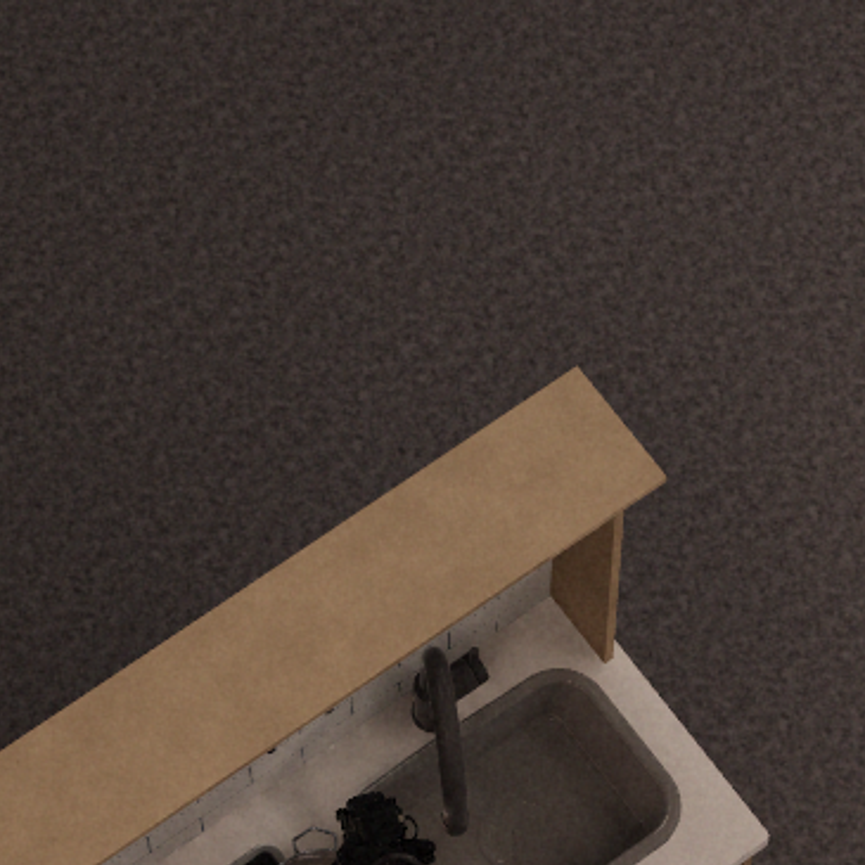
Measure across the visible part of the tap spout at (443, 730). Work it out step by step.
True size ≈ 15.6 cm
Endpoints: (431, 645), (459, 835)
Apparent size = √((459 − 431)² + (835 − 645)²) = 192 px
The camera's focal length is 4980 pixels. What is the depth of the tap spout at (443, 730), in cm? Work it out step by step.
Depth = focal length × true size / apparent size = 4980 × 15.6 / 192 = 404.6 cm
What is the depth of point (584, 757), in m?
4.165
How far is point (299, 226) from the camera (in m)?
4.987
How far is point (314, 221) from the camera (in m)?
4.989
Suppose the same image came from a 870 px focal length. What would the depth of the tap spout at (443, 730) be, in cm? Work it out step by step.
Depth = focal length × true size / apparent size = 870 × 15.6 / 192 = 70.7 cm
